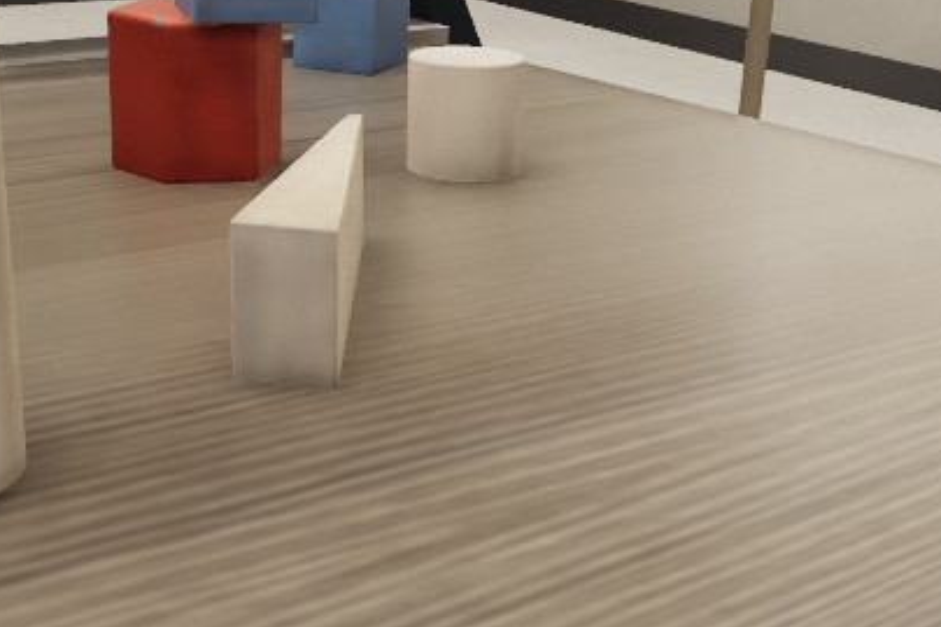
Prompt: Tell me how wide the wooden cylinder at (480, 110) is. Tell me briefly.
Response: Somewhere near 29 mm.

Prompt: Say how far the blue cube at (378, 43) is from the wooden cylinder at (480, 110). Tell me briefly.
Response: About 142 mm apart.

Prompt: Find which of the wooden cylinder at (480, 110) and the wooden triangular wedge at (306, 315) lies farther from the camera. Answer in a sentence.
Response: My answer is the wooden cylinder.

Prompt: From where this photo was taken, how far away is the blue cube at (378, 43)? Tell me briefly.
Response: Looks like 539 mm.

